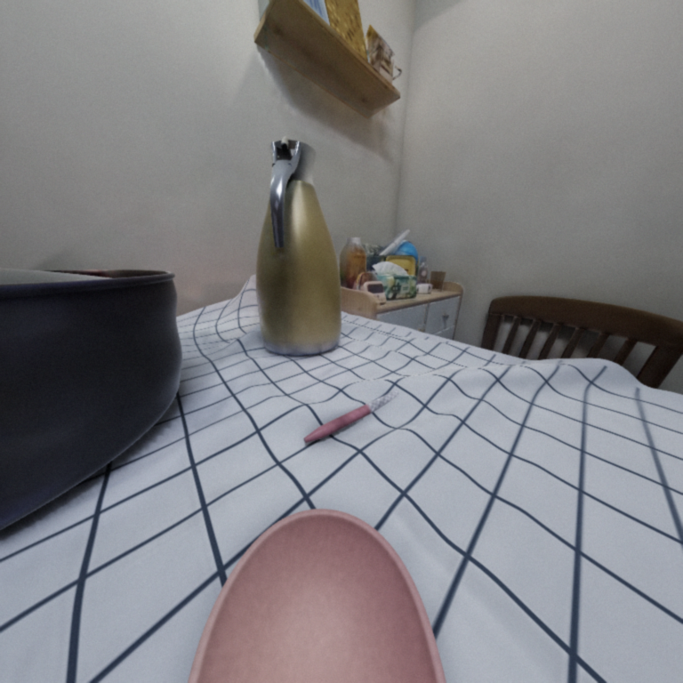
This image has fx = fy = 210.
distance camera to the red pen at (318, 433) = 168 millimetres
less depth (the wooden chair at (620, 319) vs the gold thermos jug at (309, 321)) = the gold thermos jug
sensor-to-surface at (478, 542) distance = 109 millimetres
estimated depth of the surface at (672, 454) = 162 millimetres
3D distance between the red pen at (318, 433) and the surface at (116, 380) = 139 millimetres
the surface at (116, 380) depth from viewpoint = 133 millimetres
depth order the surface at (641, 173) vs the surface at (518, 397) - farther = the surface at (641, 173)
